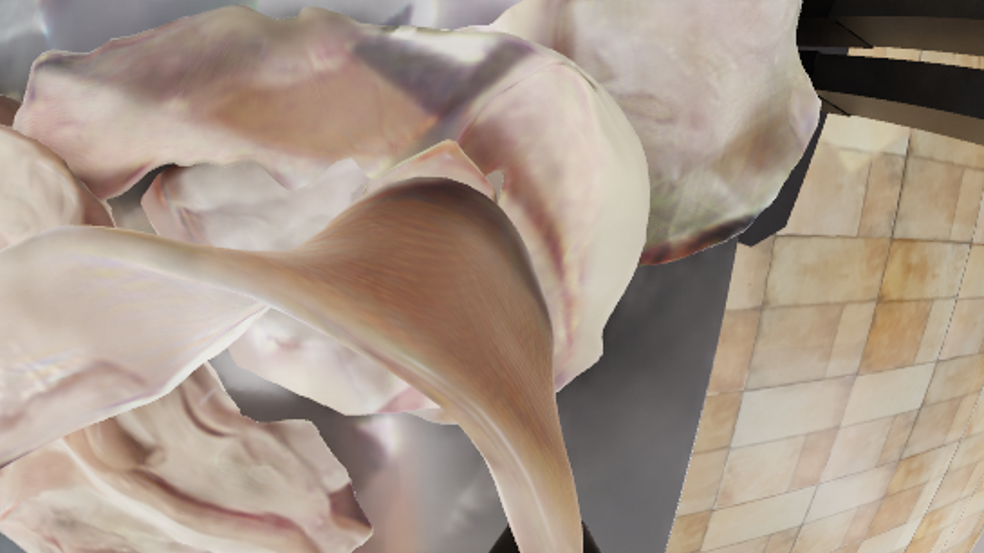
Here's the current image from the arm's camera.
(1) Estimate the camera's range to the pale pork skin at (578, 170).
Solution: 0.163 m
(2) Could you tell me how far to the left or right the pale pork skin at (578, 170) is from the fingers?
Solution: Right by 0.007 m
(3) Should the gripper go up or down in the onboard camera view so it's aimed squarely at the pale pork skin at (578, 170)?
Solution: Up
